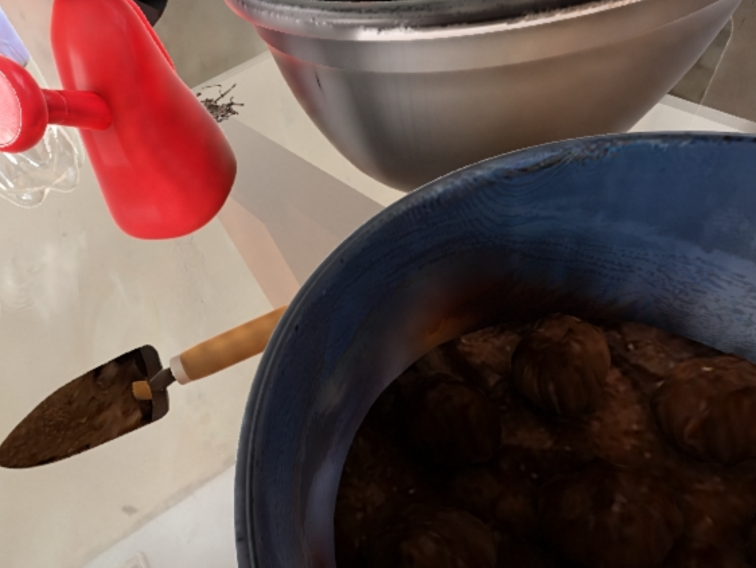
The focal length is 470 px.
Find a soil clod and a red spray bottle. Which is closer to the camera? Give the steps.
Soil clod: pixel (567, 350), depth ≈ 14.0 cm
Red spray bottle: pixel (104, 96), depth ≈ 30.6 cm
Compare the depths: 14.0 < 30.6
Closer to the camera: soil clod
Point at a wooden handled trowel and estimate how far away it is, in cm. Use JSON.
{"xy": [119, 407], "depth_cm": 28.8}
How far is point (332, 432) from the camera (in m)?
0.143
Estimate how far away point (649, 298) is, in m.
0.154
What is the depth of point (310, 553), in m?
0.116
